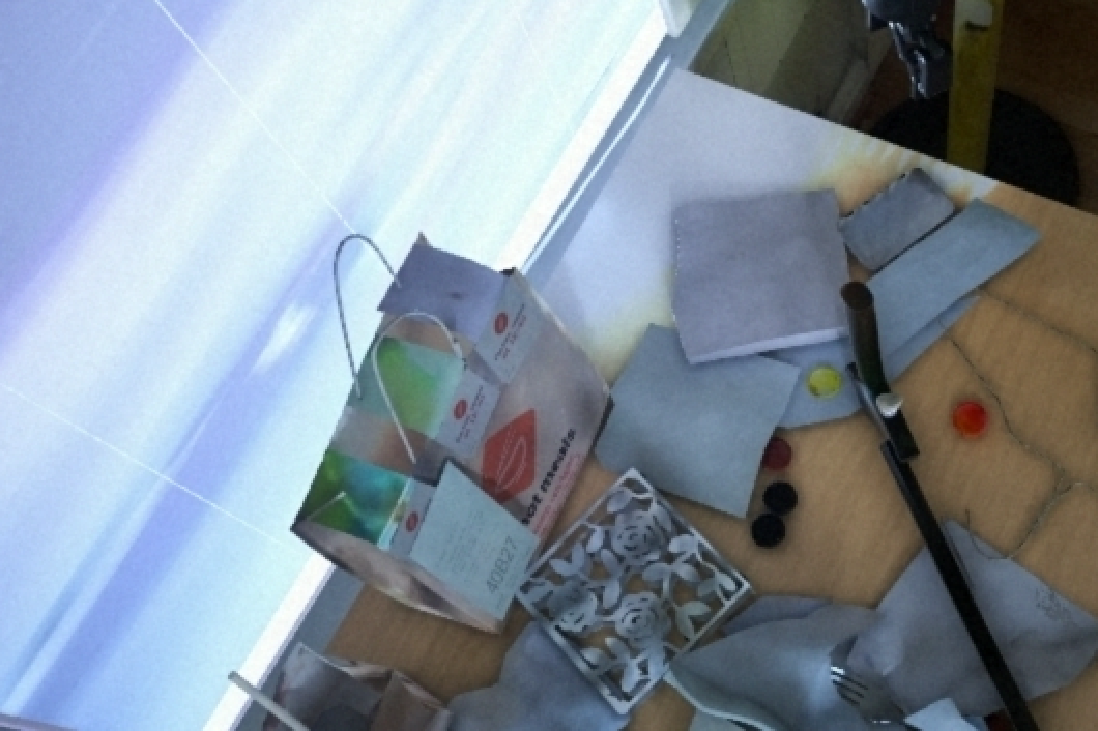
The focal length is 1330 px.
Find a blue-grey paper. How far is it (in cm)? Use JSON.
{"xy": [954, 274], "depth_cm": 128.1}
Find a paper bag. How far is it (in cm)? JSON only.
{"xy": [444, 524], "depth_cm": 104.6}
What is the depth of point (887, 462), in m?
1.178
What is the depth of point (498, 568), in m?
1.121
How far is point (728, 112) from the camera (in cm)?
142.5
